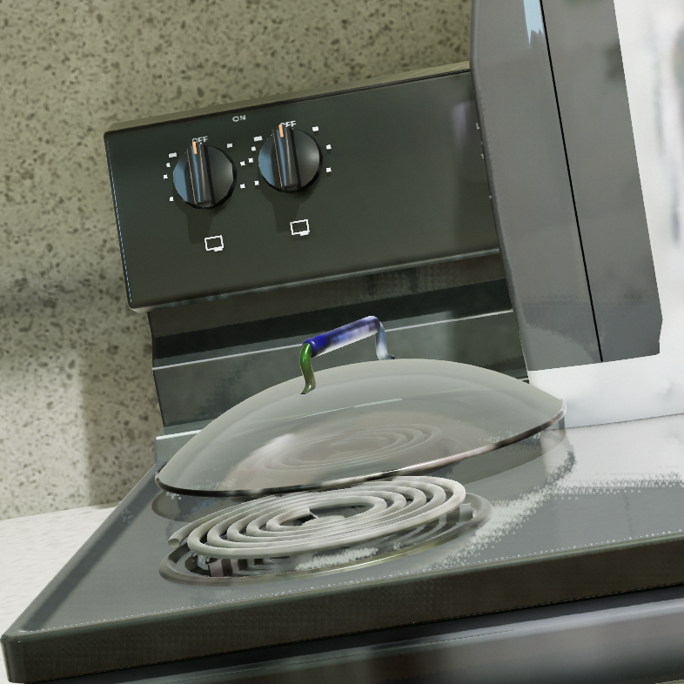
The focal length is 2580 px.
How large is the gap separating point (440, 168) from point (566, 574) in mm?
610

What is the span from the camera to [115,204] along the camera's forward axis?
81.37 inches

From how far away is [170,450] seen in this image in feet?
6.746

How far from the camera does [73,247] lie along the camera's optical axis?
7.207ft

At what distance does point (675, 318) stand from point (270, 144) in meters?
0.371

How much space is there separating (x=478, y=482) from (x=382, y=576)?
243 millimetres

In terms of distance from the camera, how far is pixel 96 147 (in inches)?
85.89

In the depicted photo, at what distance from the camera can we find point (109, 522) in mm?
1835

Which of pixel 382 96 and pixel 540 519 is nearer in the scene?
pixel 540 519

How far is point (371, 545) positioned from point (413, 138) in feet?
1.643

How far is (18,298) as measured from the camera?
220.8 centimetres

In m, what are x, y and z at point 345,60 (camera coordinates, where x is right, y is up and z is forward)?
(0.003, 0.235, 2.149)

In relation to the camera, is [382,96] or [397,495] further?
[382,96]

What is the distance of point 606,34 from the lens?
1.845 metres

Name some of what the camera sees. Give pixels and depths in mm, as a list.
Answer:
- glass lid (440, 412): 1795 mm
- soda maker (580, 211): 1868 mm

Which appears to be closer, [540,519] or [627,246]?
[540,519]

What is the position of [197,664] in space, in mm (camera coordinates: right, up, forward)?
(-86, -192, 1536)

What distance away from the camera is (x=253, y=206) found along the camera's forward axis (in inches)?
80.74
